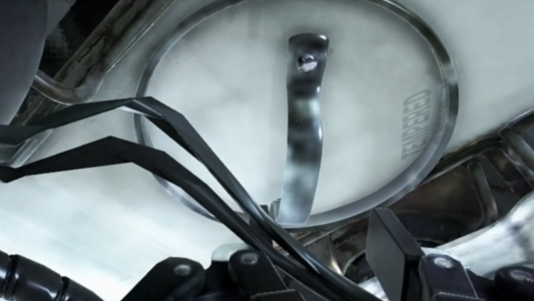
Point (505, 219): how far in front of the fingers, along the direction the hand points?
around 2.0 inches
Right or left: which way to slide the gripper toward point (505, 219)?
right
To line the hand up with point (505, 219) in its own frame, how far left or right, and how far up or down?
right by 4.2 inches / down by 0.8 inches
